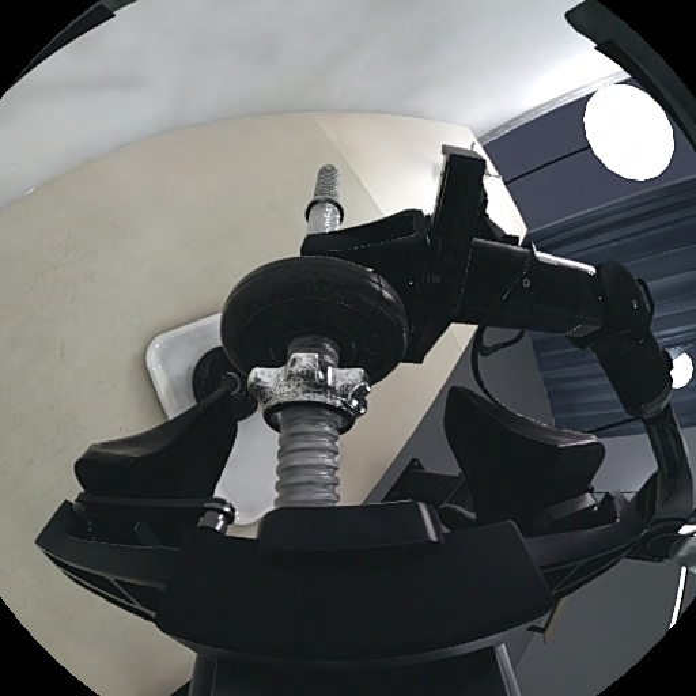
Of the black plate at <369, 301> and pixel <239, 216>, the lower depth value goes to the black plate at <369, 301>.
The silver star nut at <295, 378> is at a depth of 10.5 cm.
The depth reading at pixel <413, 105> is 75.4 cm.
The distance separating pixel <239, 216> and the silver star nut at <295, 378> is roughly 39.5 cm.
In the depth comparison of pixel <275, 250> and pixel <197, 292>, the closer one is pixel <197, 292>.
